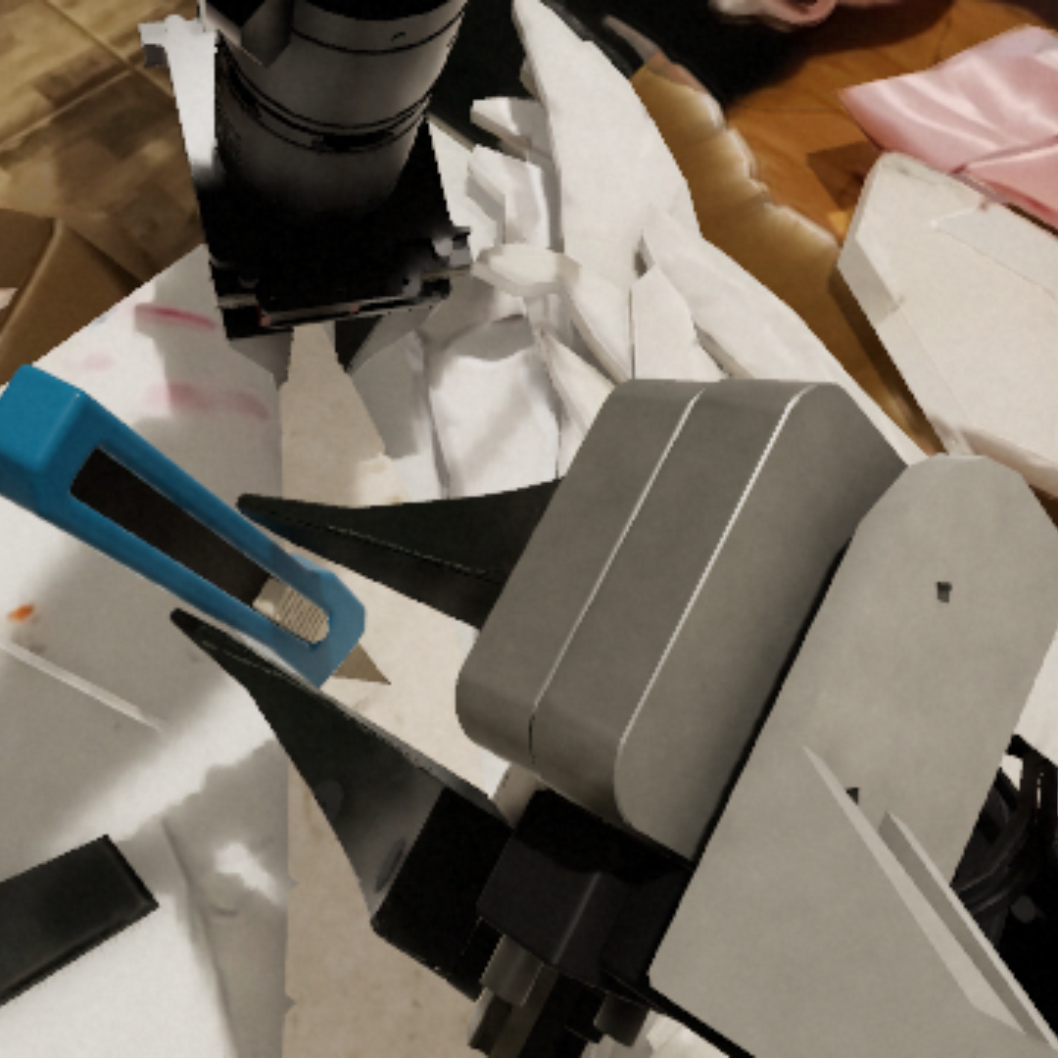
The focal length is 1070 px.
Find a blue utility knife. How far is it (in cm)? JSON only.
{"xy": [98, 459], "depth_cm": 17.7}
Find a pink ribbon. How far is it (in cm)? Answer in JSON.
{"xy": [962, 127], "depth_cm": 53.1}
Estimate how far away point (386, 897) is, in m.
0.137
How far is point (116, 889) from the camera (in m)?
0.319
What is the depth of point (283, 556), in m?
0.239
